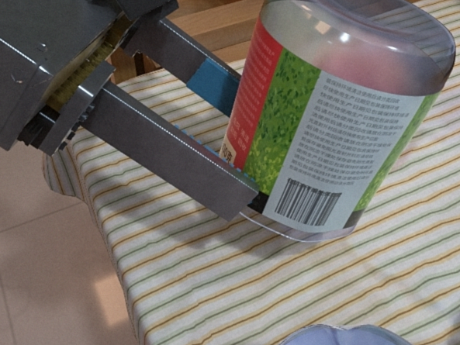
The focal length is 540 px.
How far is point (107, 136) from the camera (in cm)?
23.3
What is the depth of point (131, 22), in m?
0.259
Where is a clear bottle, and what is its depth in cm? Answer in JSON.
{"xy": [375, 58], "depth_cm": 20.2}
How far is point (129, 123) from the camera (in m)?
0.228
